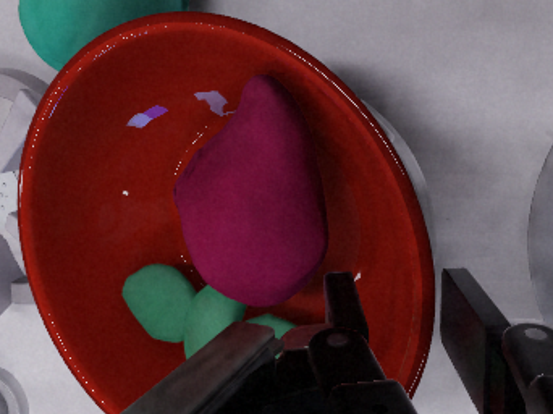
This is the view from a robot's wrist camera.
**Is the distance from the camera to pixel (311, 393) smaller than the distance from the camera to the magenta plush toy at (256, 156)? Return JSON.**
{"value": true}

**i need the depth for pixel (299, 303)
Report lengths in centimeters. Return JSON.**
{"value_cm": 24.8}

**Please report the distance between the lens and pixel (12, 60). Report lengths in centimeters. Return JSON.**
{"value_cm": 32.8}

